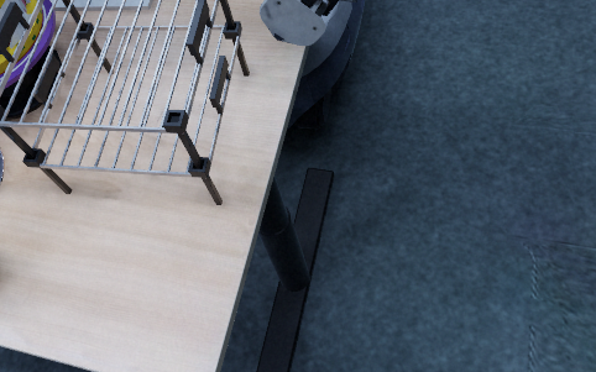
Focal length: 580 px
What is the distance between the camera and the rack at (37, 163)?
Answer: Roughly 22.0 inches
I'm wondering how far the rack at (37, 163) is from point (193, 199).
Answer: Roughly 6.3 inches
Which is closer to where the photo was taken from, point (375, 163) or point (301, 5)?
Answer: Point (301, 5)
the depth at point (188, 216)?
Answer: Roughly 23.7 inches
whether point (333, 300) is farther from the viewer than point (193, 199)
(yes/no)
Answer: Yes
